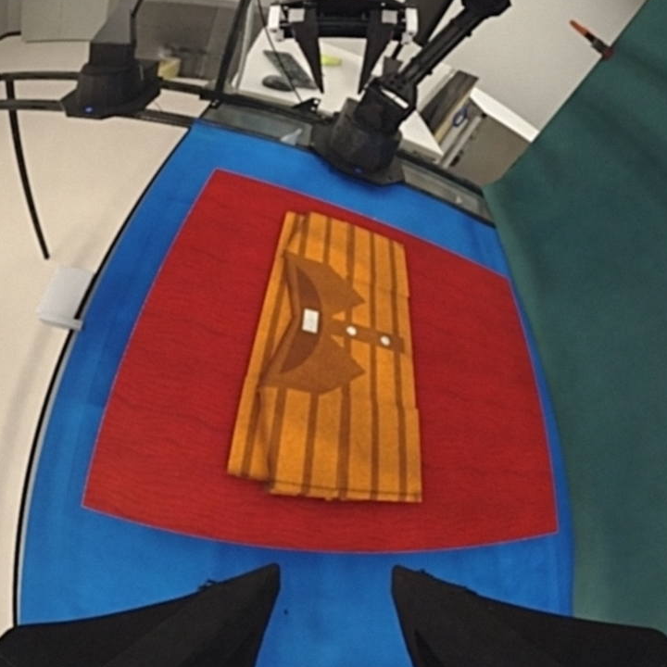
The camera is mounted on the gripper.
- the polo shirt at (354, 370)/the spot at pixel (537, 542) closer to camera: the polo shirt at (354, 370)
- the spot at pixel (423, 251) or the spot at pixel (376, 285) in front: the spot at pixel (376, 285)
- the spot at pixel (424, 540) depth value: 0.25 meters
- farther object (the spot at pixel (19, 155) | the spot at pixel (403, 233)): the spot at pixel (19, 155)
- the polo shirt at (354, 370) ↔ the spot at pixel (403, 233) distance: 0.25 meters
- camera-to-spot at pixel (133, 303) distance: 0.34 meters
